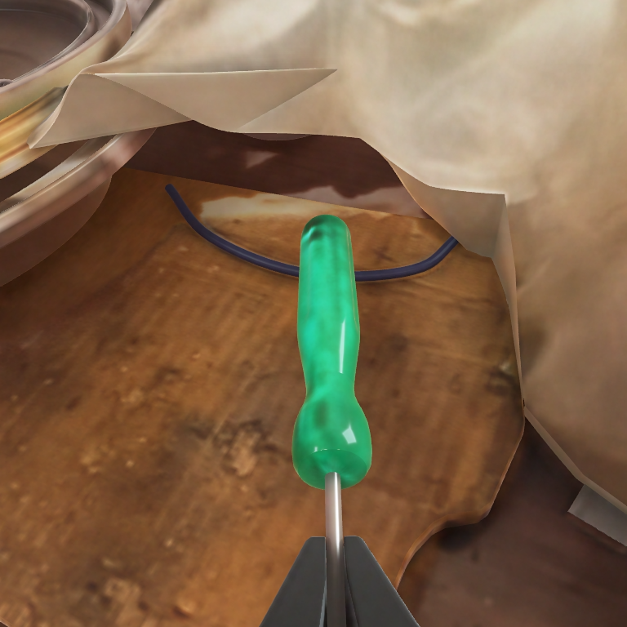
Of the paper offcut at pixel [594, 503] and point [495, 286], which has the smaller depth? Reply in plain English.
The paper offcut at pixel [594, 503] is the nearer one.
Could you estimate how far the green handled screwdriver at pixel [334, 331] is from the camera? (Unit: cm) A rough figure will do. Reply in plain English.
Its depth is about 14cm.
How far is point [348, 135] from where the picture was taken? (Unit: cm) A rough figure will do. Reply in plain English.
The depth is 19cm.
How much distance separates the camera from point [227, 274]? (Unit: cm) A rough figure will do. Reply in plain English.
23cm, roughly.
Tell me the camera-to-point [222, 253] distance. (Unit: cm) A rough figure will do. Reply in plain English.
It's 24cm away.
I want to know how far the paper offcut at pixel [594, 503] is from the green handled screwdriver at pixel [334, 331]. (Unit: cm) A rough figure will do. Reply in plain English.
Somewhere around 10cm.
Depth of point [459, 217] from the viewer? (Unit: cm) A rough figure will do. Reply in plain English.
The depth is 21cm.
